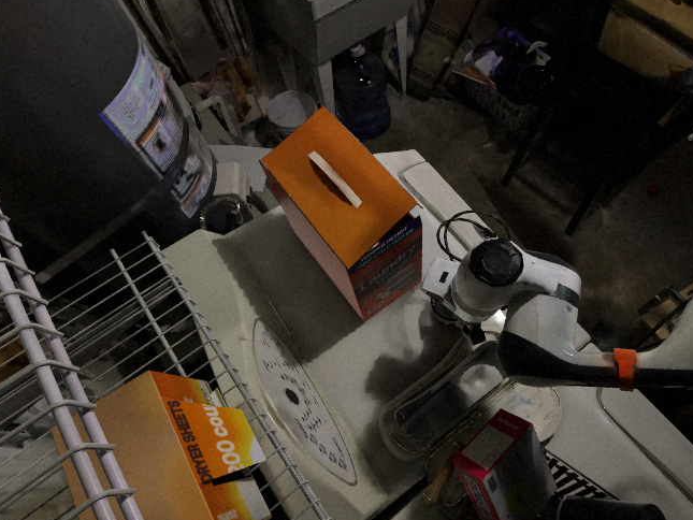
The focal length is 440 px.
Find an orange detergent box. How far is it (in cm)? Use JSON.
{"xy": [384, 260], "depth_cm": 77.3}
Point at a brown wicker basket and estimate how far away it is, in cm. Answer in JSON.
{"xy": [444, 474], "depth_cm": 67.9}
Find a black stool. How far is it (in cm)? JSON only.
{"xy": [622, 103], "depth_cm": 156.4}
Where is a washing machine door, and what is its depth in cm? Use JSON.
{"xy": [682, 458], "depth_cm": 85.5}
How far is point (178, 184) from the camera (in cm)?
104.6
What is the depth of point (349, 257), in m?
0.707
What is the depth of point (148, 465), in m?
0.423
